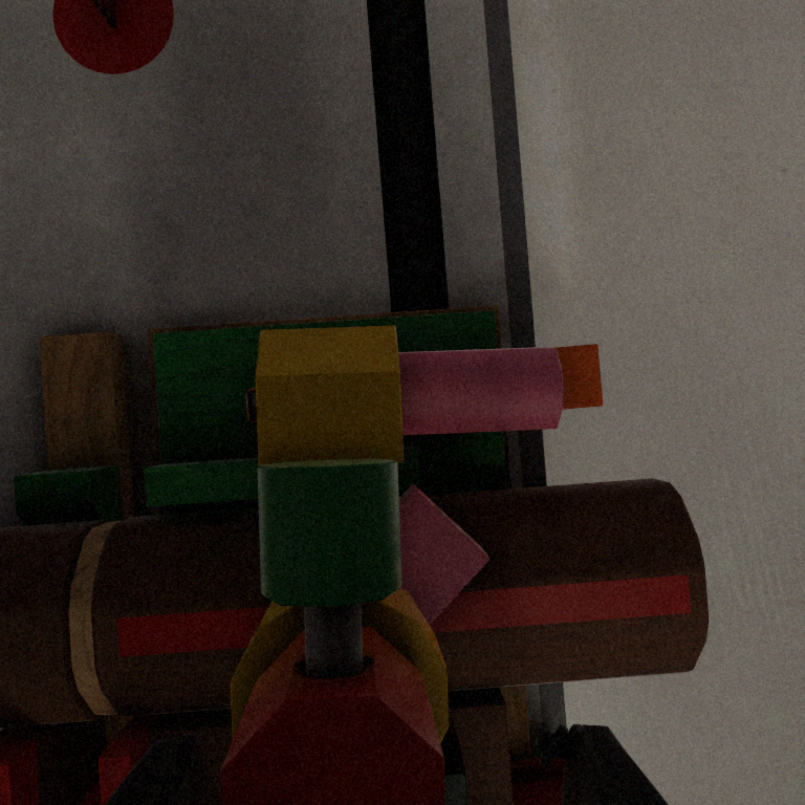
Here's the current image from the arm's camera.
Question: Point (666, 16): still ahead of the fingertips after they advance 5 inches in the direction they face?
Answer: Yes.

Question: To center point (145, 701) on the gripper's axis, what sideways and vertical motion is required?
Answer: 1.9 inches left; 2.0 inches down.

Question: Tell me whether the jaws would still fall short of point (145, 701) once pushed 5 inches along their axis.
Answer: No.

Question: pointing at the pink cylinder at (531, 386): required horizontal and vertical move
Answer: 1.2 inches right; 0.7 inches up.

